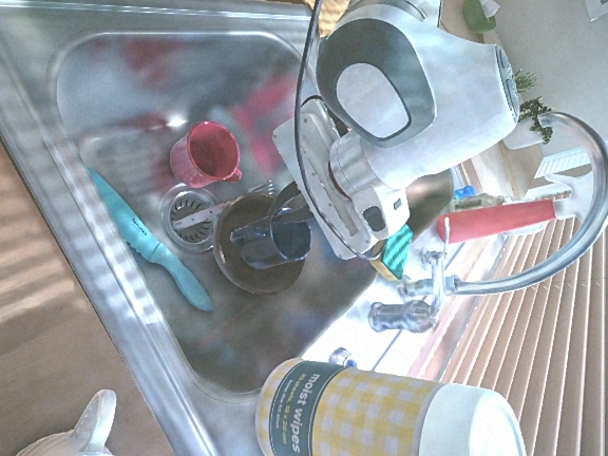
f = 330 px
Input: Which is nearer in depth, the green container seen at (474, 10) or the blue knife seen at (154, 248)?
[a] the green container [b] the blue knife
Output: b
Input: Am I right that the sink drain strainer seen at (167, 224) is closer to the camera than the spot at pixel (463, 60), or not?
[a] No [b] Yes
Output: a
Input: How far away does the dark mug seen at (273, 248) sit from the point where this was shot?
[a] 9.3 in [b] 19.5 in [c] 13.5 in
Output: b
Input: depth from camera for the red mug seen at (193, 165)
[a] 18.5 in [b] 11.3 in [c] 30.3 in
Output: a
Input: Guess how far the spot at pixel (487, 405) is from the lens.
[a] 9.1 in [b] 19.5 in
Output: a
